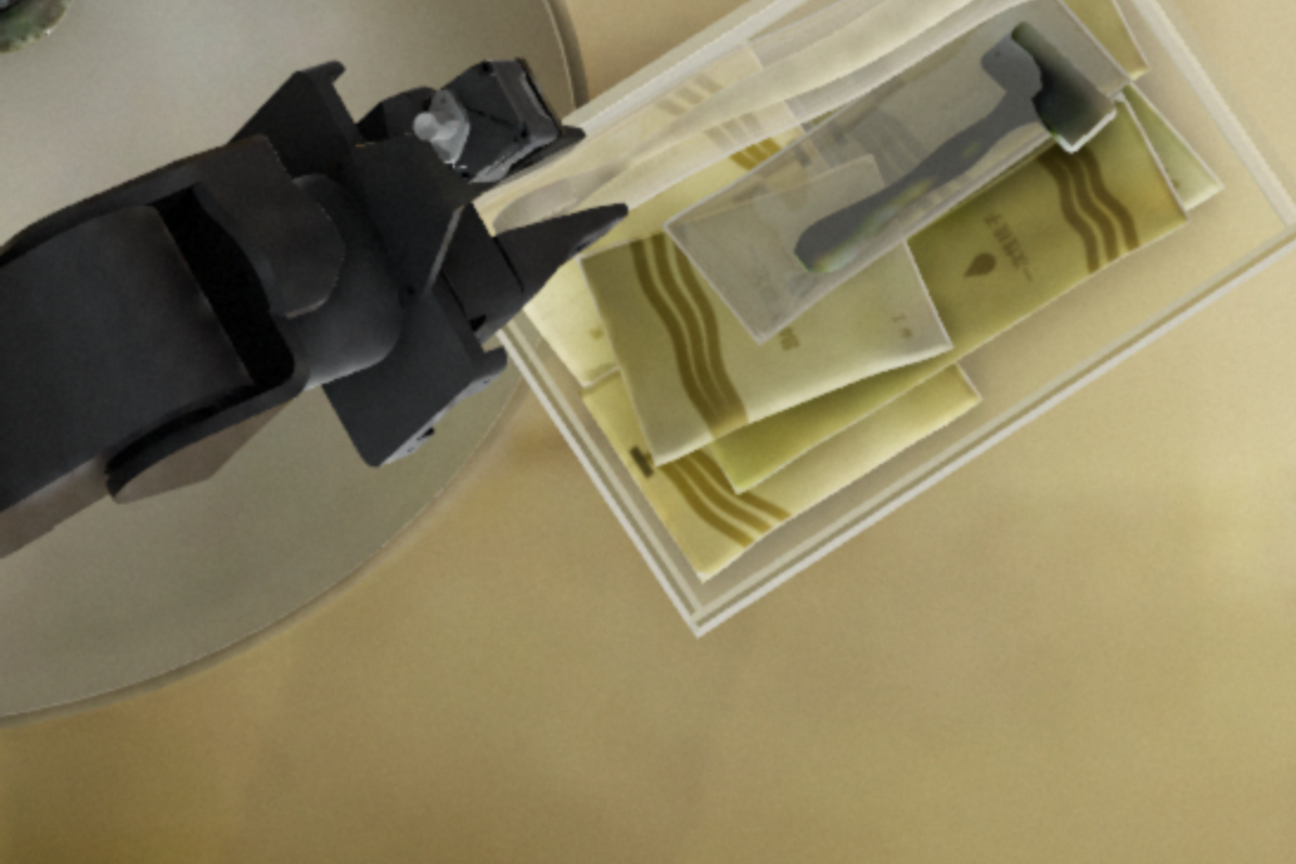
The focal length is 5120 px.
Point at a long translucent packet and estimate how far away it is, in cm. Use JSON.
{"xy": [861, 41], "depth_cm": 152.1}
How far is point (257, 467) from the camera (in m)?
1.694
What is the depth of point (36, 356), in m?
1.365
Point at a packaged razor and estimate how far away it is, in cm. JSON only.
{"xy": [1048, 76], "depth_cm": 157.6}
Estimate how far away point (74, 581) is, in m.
1.671
